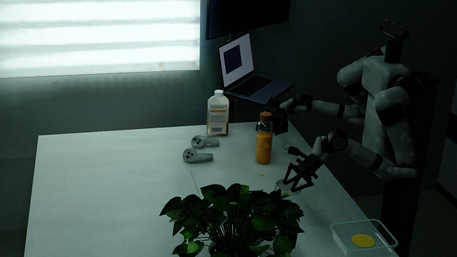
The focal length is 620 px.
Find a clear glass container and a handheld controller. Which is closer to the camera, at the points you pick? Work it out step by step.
Clear glass container: at (378, 237), depth ≈ 215.1 cm
Handheld controller: at (188, 156), depth ≈ 262.2 cm
Compare the depths: 215.1 < 262.2
Closer: clear glass container
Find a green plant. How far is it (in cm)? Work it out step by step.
Pixel: (287, 236)
Edge pixels: (170, 220), (299, 220)
Size in the image = 299 - 170 = 129 px
Real size ≈ 39.3 cm
Distance = focal length × real size / size in the image = 620 × 39.3 / 129 = 188.9 cm
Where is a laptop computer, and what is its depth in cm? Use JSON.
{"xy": [239, 66], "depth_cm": 317.4}
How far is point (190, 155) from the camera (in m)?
2.630
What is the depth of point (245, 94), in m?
3.046
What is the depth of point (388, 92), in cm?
213.4
